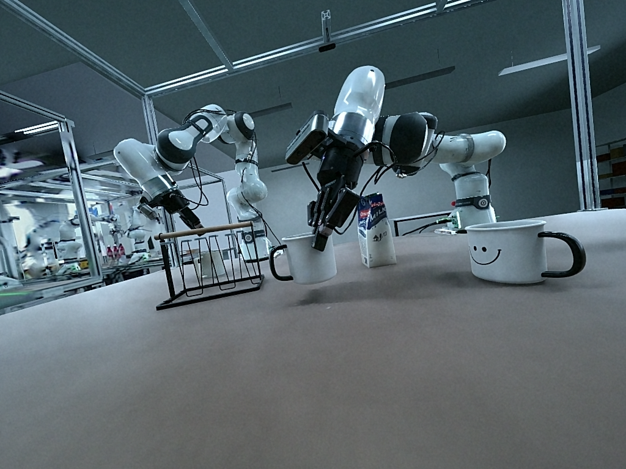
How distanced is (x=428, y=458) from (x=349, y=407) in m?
0.050

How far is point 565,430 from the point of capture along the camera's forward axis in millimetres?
104

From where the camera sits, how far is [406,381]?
0.149m

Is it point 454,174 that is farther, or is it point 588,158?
point 588,158

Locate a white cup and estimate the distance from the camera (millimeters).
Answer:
[311, 270], 311 millimeters

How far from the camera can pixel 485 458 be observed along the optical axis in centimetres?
9.8

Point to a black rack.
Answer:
(158, 307)

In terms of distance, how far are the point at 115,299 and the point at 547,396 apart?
910 mm

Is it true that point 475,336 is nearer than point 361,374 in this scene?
No

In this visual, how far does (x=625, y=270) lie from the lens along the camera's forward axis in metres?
0.275

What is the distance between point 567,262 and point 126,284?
4.684ft

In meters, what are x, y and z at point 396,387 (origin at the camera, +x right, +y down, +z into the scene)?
(0.066, 0.121, 0.145)

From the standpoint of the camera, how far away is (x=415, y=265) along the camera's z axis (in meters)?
0.459

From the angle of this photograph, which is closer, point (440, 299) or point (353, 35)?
point (440, 299)

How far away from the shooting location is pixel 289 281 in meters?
0.483

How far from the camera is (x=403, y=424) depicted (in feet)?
0.392

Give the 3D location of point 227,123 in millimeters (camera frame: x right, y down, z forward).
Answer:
(-406, -525, 871)

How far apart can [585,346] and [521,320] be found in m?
0.045

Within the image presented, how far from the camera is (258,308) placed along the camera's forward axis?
0.340 meters
